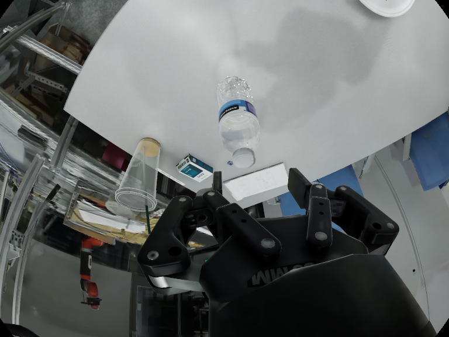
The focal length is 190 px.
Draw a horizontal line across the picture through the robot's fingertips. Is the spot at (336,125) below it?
no
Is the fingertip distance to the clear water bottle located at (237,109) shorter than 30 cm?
yes
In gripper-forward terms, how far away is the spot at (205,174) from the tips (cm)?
approximately 34.8 cm
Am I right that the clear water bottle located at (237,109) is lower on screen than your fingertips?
no
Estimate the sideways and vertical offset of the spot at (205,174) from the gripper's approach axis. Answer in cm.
left: 7.7 cm; down: 15.4 cm
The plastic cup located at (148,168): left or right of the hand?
left
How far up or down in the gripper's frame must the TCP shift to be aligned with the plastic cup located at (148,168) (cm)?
down: 7.7 cm
